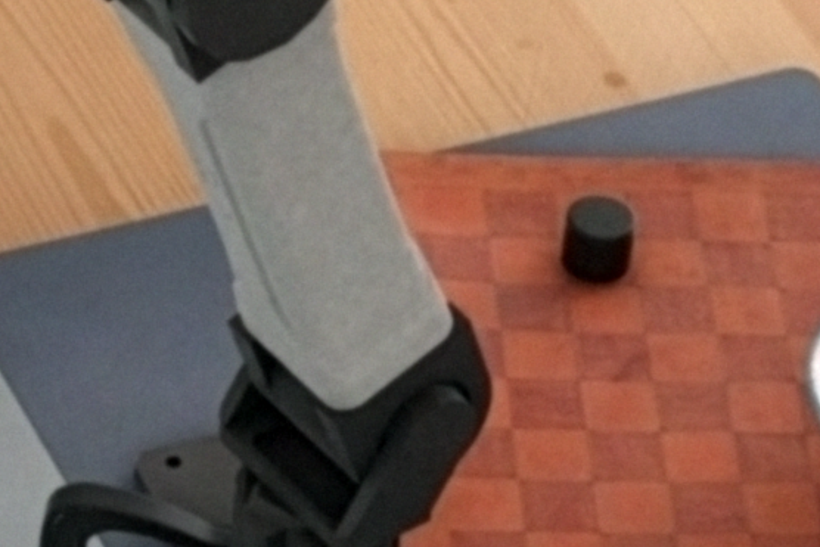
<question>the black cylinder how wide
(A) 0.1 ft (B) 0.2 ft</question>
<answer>(A) 0.1 ft</answer>
